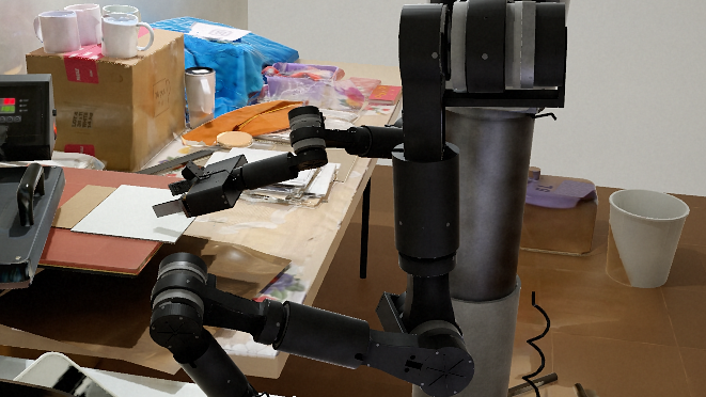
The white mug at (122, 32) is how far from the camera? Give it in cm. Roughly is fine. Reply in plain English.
From where the picture was taken, the white mug at (122, 32) is about 200 cm away.
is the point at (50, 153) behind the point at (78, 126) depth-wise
Nope.
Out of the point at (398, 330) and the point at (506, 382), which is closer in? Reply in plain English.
Checking the point at (398, 330) against the point at (506, 382), the one with less depth is the point at (398, 330).
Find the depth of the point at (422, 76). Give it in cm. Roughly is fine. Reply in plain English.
The camera is separated from the point at (422, 76) by 98 cm.
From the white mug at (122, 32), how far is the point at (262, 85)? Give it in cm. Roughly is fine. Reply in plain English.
The estimated distance from the point at (262, 85) to the white mug at (122, 32) is 68 cm.
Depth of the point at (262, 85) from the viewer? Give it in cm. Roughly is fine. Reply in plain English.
Looking through the camera, the point at (262, 85) is about 262 cm away.
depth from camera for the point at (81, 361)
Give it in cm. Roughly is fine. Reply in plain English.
From where the picture was taken, the point at (81, 361) is about 261 cm away.
